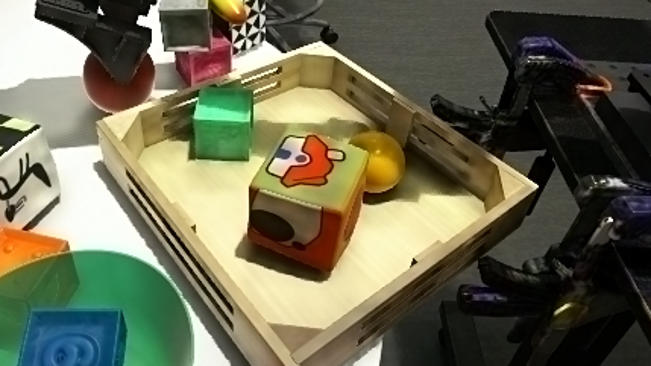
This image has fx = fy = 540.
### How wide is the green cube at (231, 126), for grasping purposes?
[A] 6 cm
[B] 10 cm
A

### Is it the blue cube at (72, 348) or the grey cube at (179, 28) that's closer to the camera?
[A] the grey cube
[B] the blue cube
B

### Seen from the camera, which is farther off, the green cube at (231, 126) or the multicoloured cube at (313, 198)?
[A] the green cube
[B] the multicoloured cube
A

